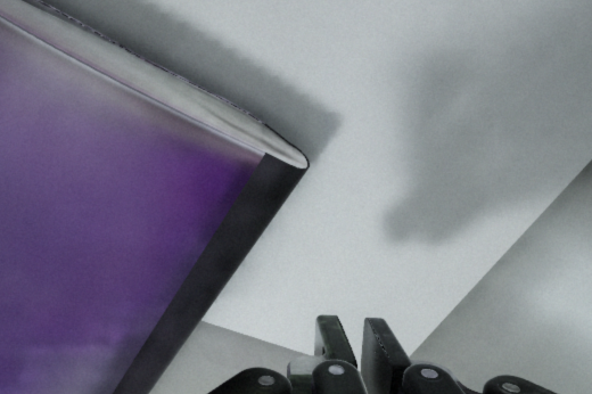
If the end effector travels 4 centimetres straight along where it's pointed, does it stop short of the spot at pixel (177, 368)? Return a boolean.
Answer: True
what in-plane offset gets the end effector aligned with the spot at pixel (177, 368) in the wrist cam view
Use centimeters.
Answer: Left: 7.6 centimetres; down: 5.5 centimetres.
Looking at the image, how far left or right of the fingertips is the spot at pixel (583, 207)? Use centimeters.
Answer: Right: 10.6 centimetres.
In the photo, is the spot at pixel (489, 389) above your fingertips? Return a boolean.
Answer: False.
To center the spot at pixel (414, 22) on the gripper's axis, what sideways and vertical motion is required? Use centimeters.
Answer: Right: 2.0 centimetres; up: 10.7 centimetres.
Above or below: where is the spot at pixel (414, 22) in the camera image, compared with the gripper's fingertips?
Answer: Above.
